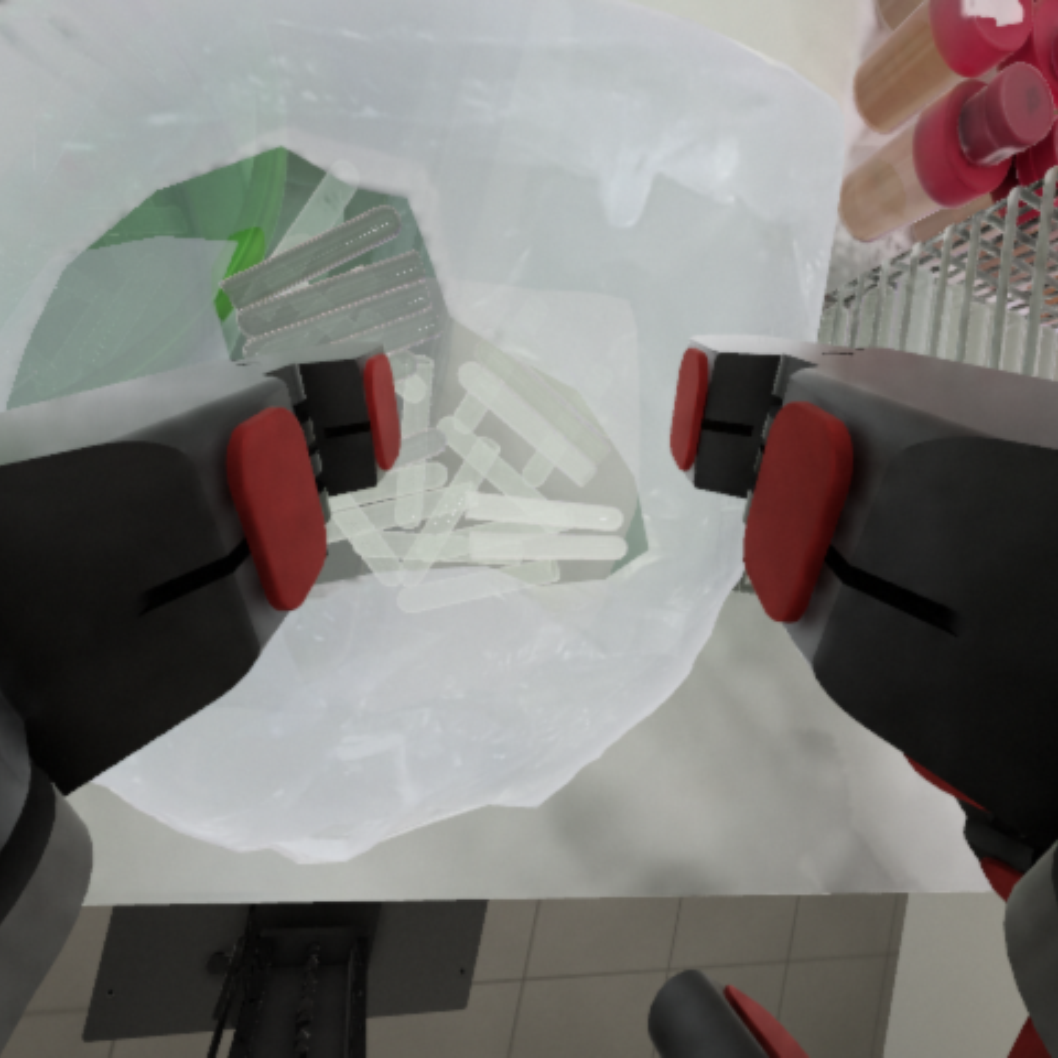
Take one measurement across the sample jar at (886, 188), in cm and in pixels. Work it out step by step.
Physical size ≈ 4.4 cm
Edge pixels: (870, 155), (905, 225)
Size in pixels = √((905 − 870)² + (225 − 155)²) = 78 px
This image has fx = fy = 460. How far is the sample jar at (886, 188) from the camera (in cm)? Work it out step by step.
Depth = focal length × physical size ÷ size in pixels = 460 × 4.4 ÷ 78 = 25.9 cm
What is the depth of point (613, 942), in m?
1.27
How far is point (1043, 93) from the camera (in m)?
0.22
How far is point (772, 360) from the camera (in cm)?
11.1
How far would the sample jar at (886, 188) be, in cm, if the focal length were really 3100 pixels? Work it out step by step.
Depth = focal length × physical size ÷ size in pixels = 3100 × 4.4 ÷ 78 = 174.9 cm
